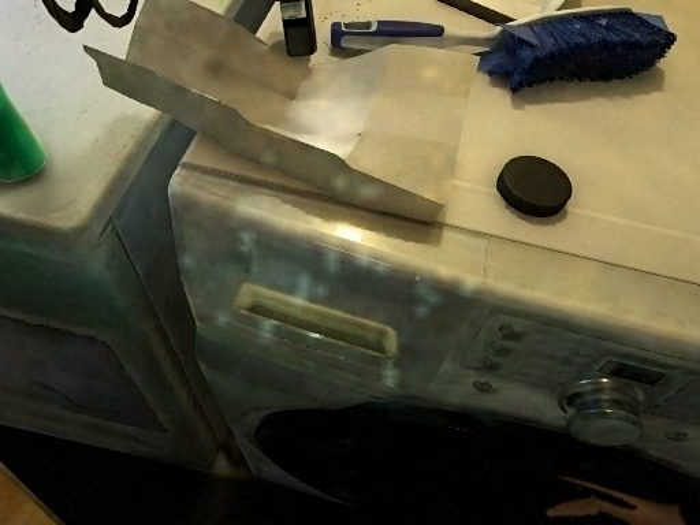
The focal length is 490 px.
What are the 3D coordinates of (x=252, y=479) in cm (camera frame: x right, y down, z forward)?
(-23.6, 52.2, 117.3)

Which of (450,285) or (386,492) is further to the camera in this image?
(386,492)

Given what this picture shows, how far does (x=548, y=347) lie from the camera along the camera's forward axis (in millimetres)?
331

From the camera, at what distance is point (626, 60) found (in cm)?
44.3

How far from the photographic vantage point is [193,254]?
0.36m

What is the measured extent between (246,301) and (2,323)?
1.256 feet

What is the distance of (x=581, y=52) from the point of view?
1.371 ft

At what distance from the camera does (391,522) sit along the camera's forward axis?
3.779 feet

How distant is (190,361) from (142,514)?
57.6 cm

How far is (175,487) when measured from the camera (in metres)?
1.15

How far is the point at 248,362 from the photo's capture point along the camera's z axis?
466 mm

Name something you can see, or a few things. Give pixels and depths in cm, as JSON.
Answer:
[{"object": "black round cap", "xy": [553, 189], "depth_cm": 34.7}, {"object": "paper towel", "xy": [414, 175], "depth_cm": 31.4}]

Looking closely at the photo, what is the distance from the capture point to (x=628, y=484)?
417mm

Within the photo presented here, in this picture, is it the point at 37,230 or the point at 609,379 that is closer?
the point at 609,379

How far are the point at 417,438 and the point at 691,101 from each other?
39.9 centimetres

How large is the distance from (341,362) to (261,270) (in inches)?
4.72

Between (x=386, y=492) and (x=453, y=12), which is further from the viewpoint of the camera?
(x=386, y=492)

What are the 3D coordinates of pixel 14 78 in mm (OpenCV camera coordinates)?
(-340, -186, 493)
